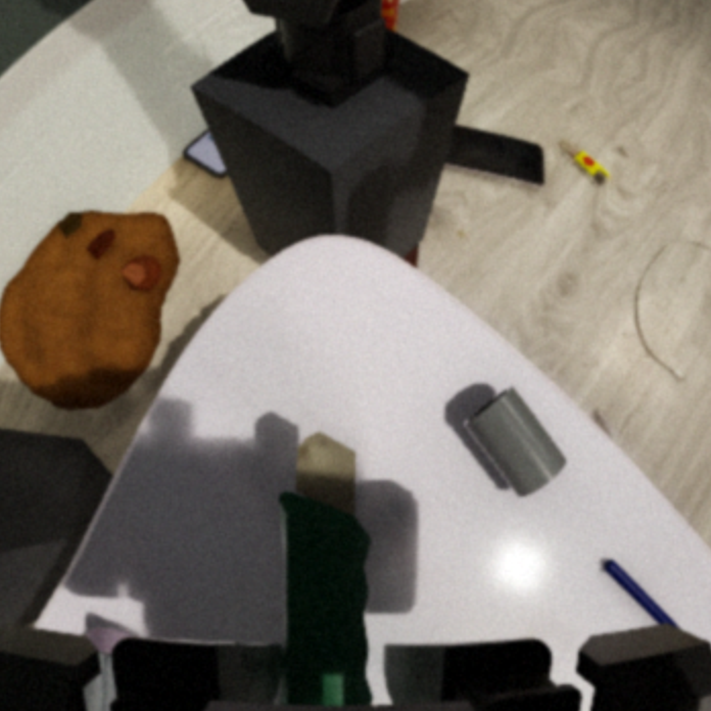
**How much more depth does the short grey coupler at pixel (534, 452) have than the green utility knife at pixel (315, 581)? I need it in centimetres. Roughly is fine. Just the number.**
6

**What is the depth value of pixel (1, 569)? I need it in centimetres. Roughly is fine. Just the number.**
24

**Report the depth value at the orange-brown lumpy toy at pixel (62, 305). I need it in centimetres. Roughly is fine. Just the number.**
44

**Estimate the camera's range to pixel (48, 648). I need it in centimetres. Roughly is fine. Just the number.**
7

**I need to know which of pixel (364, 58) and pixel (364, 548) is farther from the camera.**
pixel (364, 58)

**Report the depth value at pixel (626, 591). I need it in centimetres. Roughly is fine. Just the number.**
21

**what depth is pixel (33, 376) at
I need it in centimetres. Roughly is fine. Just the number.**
43

